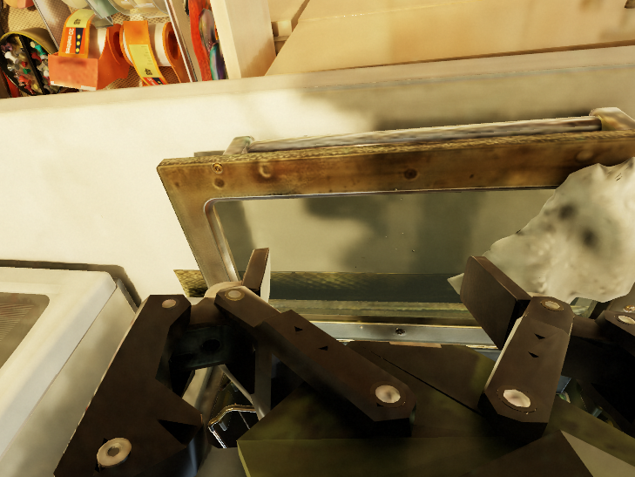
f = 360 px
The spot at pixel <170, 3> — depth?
14.7 in
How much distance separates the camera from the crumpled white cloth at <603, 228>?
8.7 in
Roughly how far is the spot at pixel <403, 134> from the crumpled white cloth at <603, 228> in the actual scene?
5.2 in
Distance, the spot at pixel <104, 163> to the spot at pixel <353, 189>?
9.4 in
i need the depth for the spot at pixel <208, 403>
12.5 in
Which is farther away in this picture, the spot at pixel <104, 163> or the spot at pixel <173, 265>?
the spot at pixel <173, 265>
